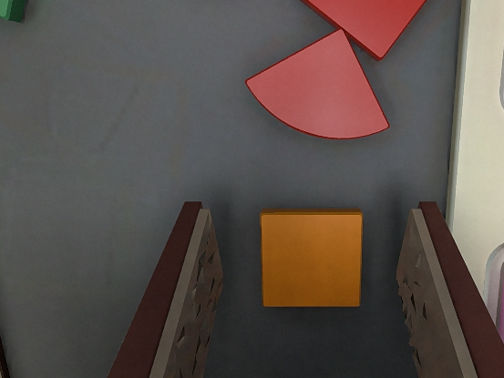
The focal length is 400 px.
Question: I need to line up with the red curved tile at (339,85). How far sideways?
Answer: right: 0.007 meters

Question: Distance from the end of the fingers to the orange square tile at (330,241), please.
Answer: 0.012 meters

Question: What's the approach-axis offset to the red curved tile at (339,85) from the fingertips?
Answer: 0.025 meters

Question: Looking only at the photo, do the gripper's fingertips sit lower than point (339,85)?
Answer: yep

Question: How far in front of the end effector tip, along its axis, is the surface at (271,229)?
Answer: 0.009 meters

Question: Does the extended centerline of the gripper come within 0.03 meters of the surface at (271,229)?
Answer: yep

